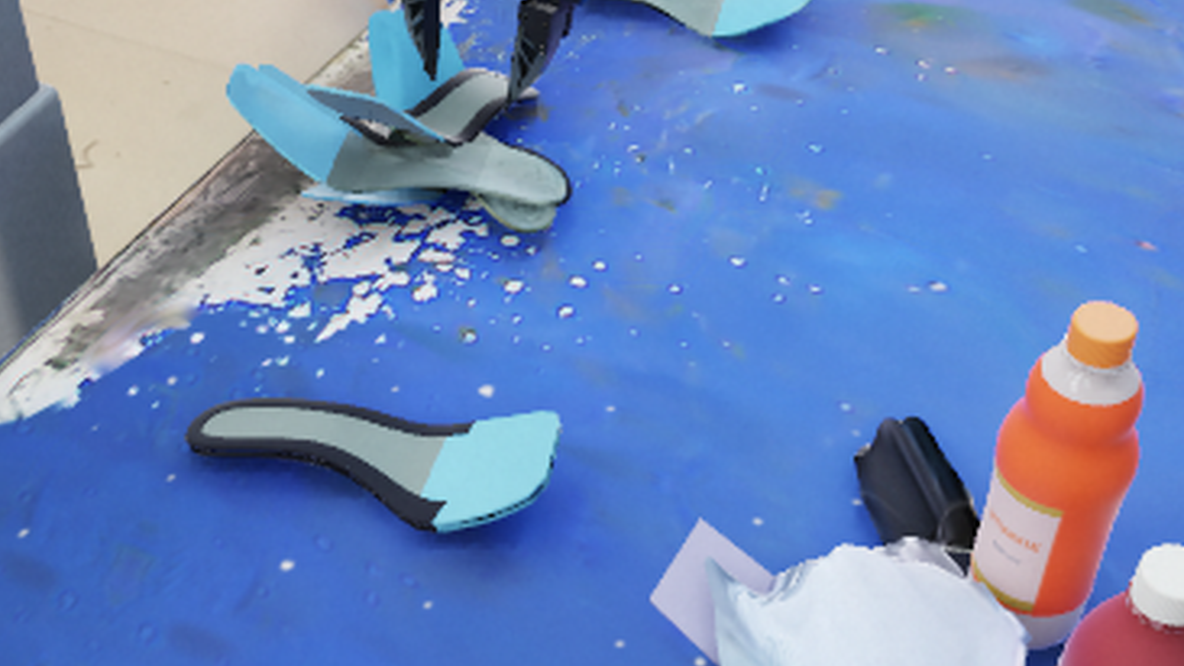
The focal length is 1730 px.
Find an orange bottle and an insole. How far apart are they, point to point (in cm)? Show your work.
Orange bottle: at (1075, 408), depth ≈ 81.7 cm
Insole: at (473, 95), depth ≈ 124.4 cm
Difference across the image ≈ 39.5 cm
Depth difference = 124.4 − 81.7 = 42.7 cm
Straight-line distance = √(difference across the image² + depth difference²) = √(39.5² + 42.7²) = 58.2 cm
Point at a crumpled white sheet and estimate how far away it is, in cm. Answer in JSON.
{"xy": [897, 651], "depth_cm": 90.1}
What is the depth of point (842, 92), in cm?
132.0
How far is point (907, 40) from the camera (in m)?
1.373
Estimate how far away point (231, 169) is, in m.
1.241
